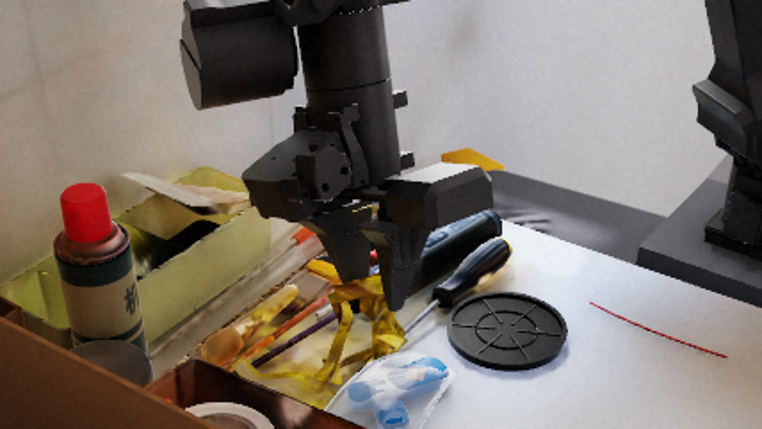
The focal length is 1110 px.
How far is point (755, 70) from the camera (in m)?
0.81
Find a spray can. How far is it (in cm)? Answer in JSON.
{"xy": [102, 299], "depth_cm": 71.6}
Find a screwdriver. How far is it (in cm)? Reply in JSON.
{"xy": [470, 267], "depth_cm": 87.9}
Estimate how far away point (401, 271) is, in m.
0.75
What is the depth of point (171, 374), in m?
0.70
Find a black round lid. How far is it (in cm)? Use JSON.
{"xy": [529, 340], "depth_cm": 83.3}
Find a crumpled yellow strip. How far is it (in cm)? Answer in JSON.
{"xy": [330, 372], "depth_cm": 79.2}
